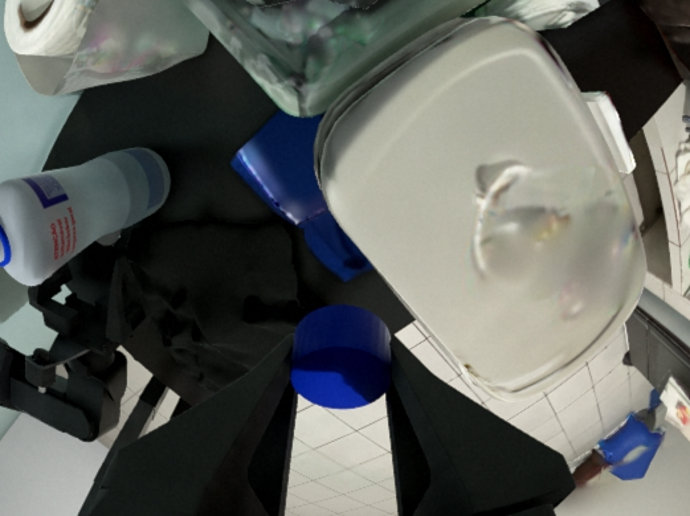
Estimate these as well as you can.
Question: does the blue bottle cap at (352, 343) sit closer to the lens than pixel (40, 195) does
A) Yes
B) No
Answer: A) Yes

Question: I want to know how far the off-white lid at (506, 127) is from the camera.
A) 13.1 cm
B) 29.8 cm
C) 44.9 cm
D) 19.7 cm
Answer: A) 13.1 cm

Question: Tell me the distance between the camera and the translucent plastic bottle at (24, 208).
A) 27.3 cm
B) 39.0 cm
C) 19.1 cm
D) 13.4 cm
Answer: D) 13.4 cm

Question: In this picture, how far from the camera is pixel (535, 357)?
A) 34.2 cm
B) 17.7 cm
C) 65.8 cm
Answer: B) 17.7 cm

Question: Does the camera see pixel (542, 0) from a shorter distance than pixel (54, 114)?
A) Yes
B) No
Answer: A) Yes

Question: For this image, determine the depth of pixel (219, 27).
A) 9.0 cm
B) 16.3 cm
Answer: B) 16.3 cm

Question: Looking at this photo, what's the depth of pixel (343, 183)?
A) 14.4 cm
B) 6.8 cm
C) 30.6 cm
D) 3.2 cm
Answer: A) 14.4 cm

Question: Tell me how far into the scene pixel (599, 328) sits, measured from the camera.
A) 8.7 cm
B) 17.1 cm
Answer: B) 17.1 cm

